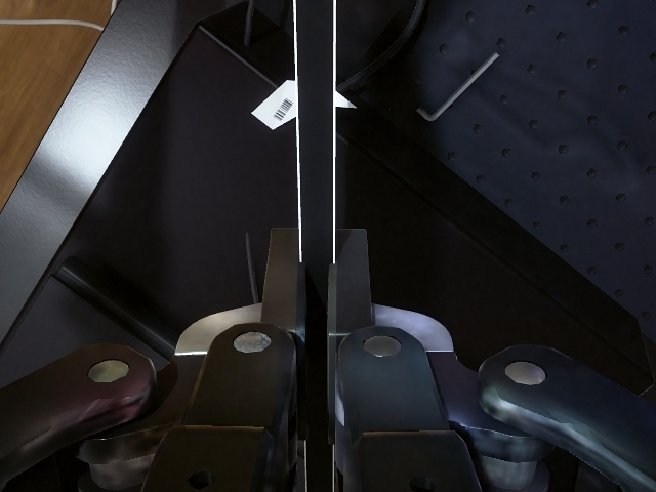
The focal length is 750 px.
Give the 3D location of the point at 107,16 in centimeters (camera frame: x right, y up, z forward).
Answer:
(-38.9, 40.3, 132.3)

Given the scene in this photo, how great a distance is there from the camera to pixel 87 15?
1331 mm

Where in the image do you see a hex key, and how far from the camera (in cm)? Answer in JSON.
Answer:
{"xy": [438, 115], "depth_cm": 49.4}

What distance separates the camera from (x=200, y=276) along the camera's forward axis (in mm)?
505

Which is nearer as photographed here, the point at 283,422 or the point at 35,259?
the point at 283,422

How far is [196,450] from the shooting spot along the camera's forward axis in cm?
7.8

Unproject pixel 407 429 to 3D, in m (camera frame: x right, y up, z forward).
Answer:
(0.009, -0.021, 0.087)

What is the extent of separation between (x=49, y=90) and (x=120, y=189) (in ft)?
3.384

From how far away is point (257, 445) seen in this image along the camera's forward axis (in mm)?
78

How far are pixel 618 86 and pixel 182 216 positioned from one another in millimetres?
287

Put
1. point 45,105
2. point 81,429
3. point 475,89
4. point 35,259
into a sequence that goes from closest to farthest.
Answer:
point 81,429 → point 475,89 → point 35,259 → point 45,105

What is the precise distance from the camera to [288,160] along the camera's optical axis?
1.491 feet

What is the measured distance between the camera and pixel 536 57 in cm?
47.0

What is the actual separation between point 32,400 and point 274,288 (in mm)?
42

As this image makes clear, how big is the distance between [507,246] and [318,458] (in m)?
0.345

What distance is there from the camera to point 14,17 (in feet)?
4.475

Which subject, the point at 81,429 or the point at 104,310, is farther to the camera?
the point at 104,310

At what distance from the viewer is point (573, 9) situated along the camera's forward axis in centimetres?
45.3
